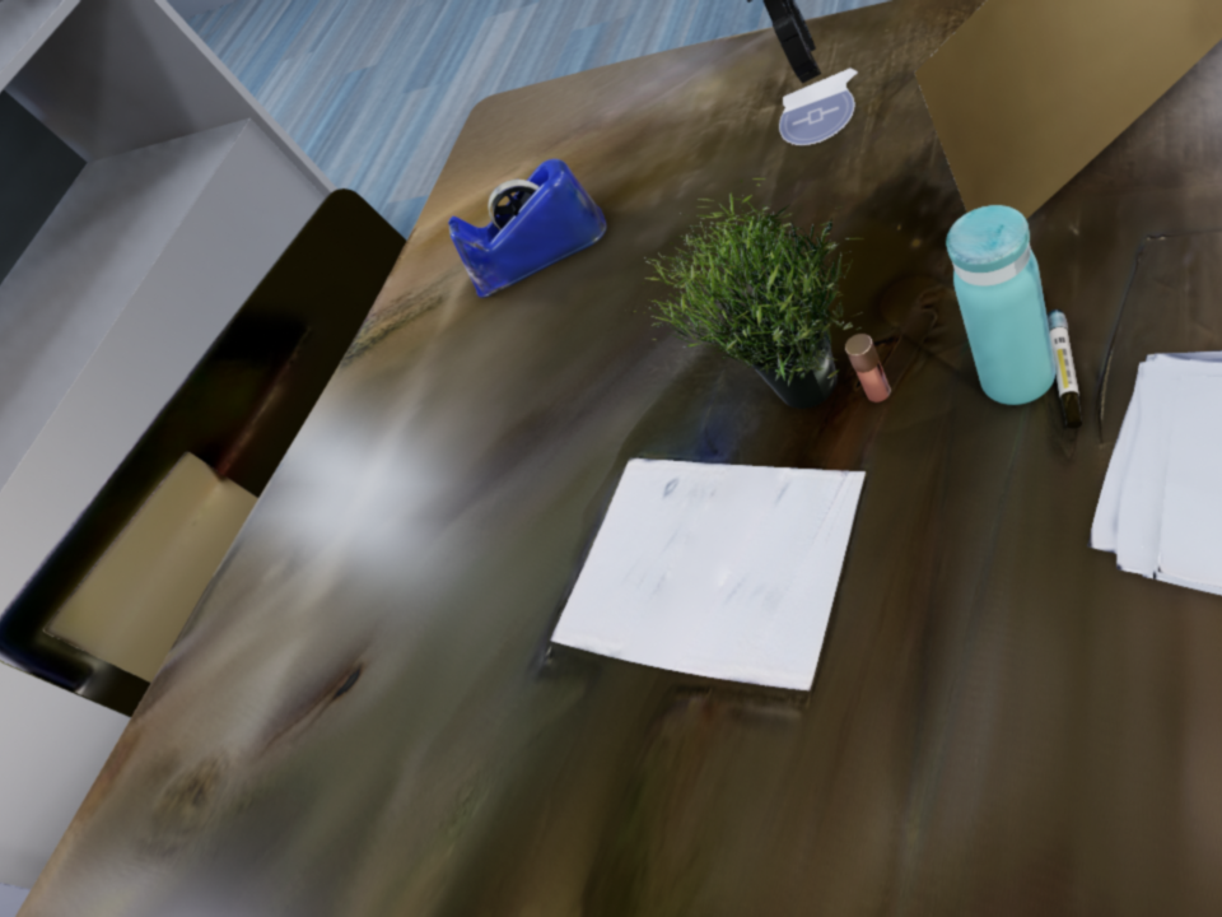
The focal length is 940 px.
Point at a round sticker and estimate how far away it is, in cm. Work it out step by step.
Location: (815, 112)
Endpoints: (779, 128), (852, 97)
Size in the image = sqrt((852 - 779)^2 + (128 - 97)^2) = 79 px
Physical size ≈ 10.4 cm
Distance from the camera = focal length * physical size / size in the image = 940 * 10.4 / 79 = 123.7 cm
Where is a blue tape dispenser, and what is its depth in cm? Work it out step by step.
Location: (568, 228)
Endpoints: (460, 257), (588, 193)
Size in the image = sqrt((588 - 460)^2 + (257 - 193)^2) = 143 px
Physical size ≈ 19.4 cm
Distance from the camera = focal length * physical size / size in the image = 940 * 19.4 / 143 = 127.5 cm
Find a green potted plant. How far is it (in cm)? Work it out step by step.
Location: (793, 349)
Endpoints: (673, 262), (842, 323)
Size in the image = sqrt((842 - 673)^2 + (323 - 262)^2) = 180 px
Physical size ≈ 16.7 cm
Distance from the camera = focal length * physical size / size in the image = 940 * 16.7 / 180 = 87.2 cm
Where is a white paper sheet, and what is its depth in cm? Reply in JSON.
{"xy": [691, 594], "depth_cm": 92.3}
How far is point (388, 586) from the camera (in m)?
1.10
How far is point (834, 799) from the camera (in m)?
0.76
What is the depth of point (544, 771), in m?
0.89
